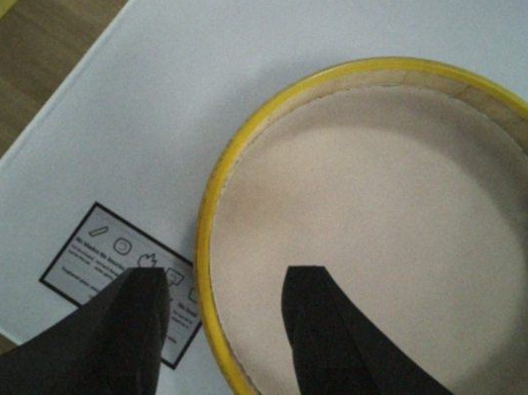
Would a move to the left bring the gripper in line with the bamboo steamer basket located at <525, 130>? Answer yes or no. No
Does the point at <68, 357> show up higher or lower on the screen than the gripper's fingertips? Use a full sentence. In the image, the point at <68, 357> appears lower than the gripper's fingertips.
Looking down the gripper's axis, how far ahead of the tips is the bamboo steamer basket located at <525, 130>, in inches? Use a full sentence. The axial distance from the jaws to the bamboo steamer basket located at <525, 130> is 3.2 inches.
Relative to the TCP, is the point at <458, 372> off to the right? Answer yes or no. Yes
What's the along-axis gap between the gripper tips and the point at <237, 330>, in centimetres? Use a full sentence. The along-axis distance from the fingertips to the point at <237, 330> works out to 5.0 centimetres.
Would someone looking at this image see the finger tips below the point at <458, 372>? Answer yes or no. No.
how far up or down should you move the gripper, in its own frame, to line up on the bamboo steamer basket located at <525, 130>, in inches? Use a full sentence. In the tool frame, the vertical correction needed to align with the bamboo steamer basket located at <525, 130> is 1.6 inches up.
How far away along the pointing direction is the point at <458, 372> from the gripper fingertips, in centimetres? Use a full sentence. Moving straight along its axis, the tool tip reaches the level of the point at <458, 372> after 3.9 centimetres.
